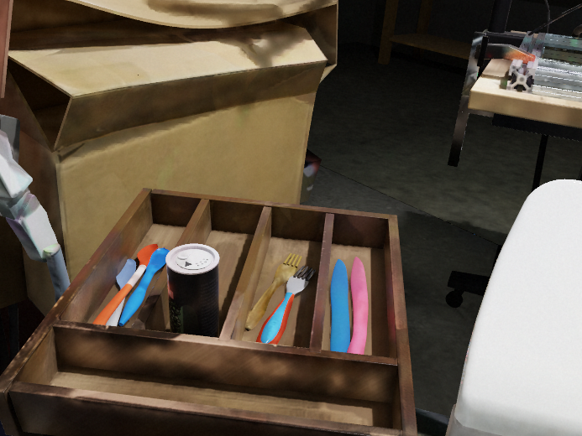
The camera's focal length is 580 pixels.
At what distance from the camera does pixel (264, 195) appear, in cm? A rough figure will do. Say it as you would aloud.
One hundred five centimetres.

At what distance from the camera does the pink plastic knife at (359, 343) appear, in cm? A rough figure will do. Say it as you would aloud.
Fifty centimetres.

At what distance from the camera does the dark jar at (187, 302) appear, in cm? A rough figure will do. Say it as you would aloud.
Forty-five centimetres.

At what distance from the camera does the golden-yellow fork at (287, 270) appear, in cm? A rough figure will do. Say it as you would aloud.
Sixty centimetres.

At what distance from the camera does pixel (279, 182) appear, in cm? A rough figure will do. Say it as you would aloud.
One hundred six centimetres.

